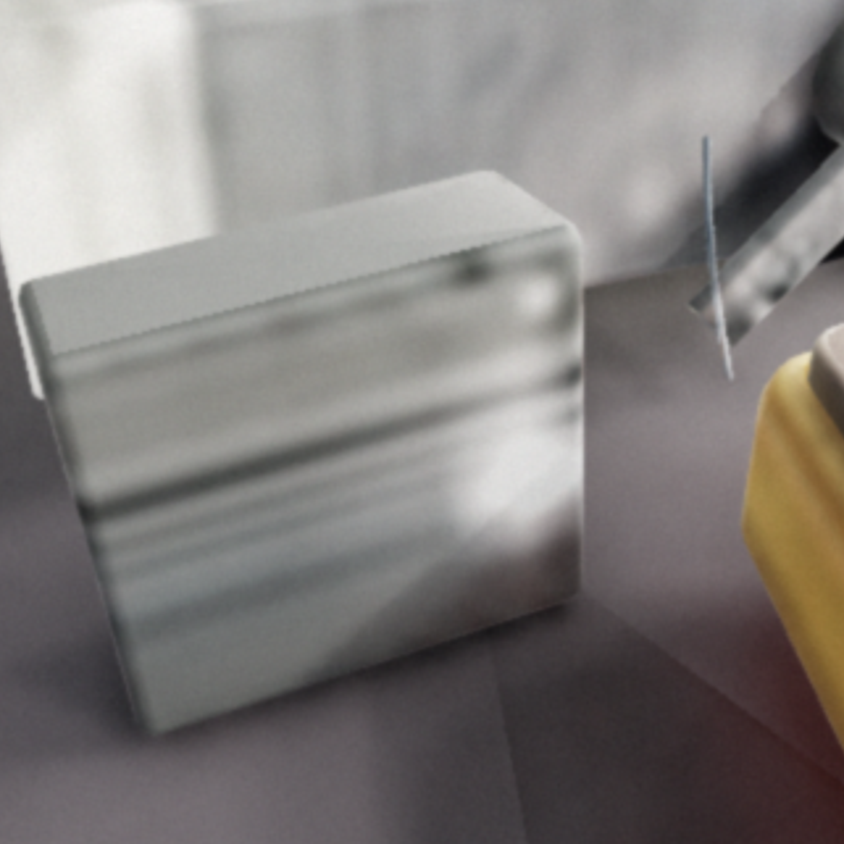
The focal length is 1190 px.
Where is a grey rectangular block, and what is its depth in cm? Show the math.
Position in the image: (227, 516)
Edge pixels: (76, 512), (583, 367)
Span in the image = √((583 - 76)² + (512 - 367)²) = 527 px
True span ≈ 8.8 cm
Depth = focal length × true span / span in the image = 1190 × 8.8 / 527 = 19.9 cm
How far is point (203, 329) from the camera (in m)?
0.179
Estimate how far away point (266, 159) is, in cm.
25.2
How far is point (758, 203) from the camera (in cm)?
29.6
